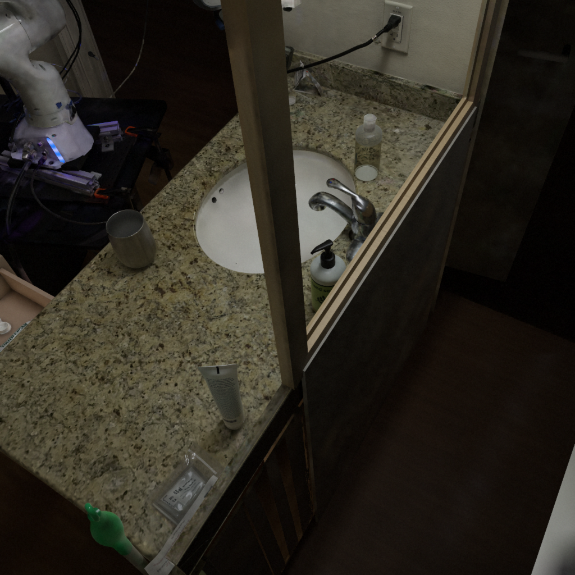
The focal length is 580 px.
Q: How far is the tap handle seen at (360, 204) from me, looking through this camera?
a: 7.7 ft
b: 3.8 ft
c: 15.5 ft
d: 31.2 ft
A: b
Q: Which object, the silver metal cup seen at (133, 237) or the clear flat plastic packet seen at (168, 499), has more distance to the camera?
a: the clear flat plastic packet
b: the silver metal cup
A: b
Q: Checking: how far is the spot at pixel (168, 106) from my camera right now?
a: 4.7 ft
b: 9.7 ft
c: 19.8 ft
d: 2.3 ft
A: b
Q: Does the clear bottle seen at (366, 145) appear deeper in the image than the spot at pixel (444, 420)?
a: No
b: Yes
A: a
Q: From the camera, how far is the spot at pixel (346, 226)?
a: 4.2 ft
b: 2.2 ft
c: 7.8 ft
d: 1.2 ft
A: a
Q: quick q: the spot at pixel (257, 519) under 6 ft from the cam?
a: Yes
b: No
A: a
